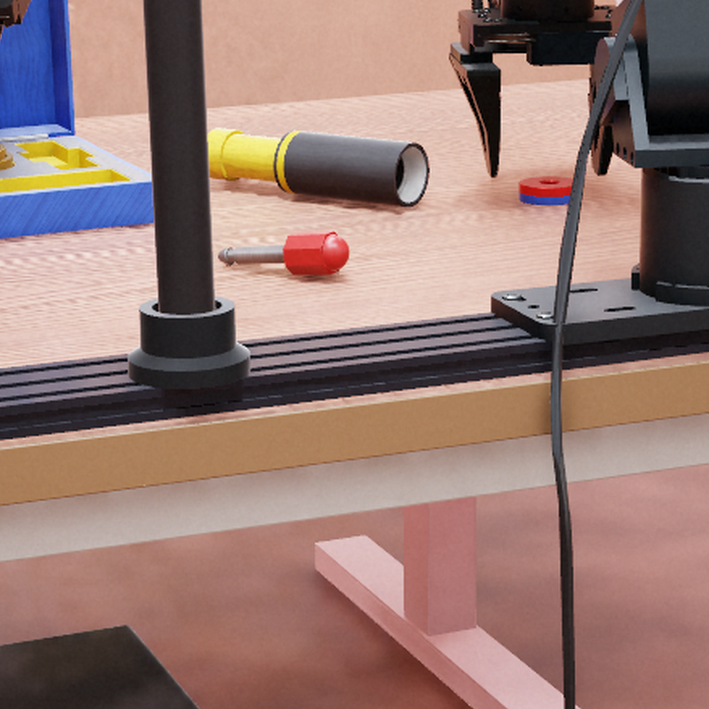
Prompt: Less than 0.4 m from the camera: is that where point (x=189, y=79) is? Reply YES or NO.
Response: NO

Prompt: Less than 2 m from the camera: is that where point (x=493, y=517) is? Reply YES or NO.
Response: NO

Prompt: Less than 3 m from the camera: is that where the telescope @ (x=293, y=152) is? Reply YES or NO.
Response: YES

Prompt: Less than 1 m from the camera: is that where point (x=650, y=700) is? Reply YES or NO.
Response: NO

